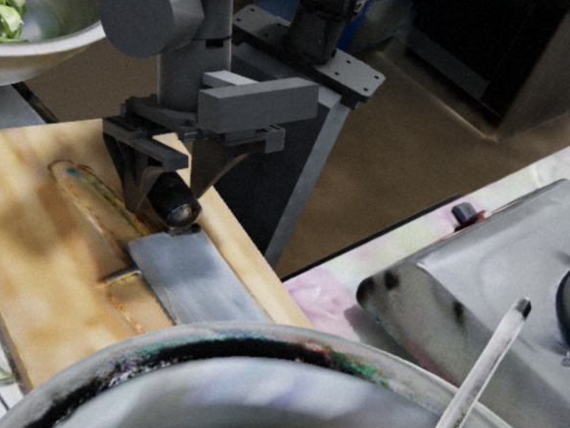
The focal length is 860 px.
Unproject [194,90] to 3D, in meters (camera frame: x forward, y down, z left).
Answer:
(0.658, -0.094, 0.069)

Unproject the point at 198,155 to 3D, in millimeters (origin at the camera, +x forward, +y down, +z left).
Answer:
(761, -52, 76)

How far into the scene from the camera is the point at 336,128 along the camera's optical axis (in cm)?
115.2

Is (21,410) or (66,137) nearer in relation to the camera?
(21,410)

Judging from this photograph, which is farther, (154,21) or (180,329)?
(154,21)

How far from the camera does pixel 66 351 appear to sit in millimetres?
617

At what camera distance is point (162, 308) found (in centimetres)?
67.8

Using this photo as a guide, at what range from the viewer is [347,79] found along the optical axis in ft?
3.438

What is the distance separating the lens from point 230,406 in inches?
21.55

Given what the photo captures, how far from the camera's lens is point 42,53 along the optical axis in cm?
72.4

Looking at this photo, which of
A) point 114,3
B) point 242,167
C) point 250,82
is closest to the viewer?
point 114,3

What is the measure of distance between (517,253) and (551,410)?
153 millimetres

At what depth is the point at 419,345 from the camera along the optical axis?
72.4 cm

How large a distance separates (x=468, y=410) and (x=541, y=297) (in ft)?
0.697

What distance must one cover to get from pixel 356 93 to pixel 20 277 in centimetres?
51.5

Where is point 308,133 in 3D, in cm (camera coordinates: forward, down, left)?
(104.9, -9.7, -2.8)

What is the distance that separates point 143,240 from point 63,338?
124mm

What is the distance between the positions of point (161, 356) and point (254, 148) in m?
0.248

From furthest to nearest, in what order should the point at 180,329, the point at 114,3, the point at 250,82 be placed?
the point at 250,82
the point at 114,3
the point at 180,329

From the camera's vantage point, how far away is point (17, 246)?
2.212 feet

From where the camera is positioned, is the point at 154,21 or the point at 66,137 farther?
the point at 66,137

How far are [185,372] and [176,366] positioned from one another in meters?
0.010

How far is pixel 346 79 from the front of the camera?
1.047 meters
